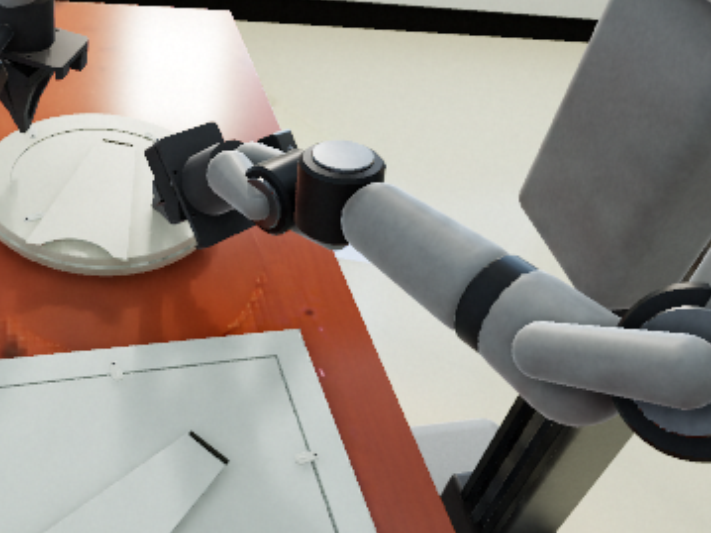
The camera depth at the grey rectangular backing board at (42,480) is 550 millimeters.
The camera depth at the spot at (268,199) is 611 millimeters.
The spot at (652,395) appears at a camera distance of 388 millimeters.
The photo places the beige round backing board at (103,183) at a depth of 781 millimeters.
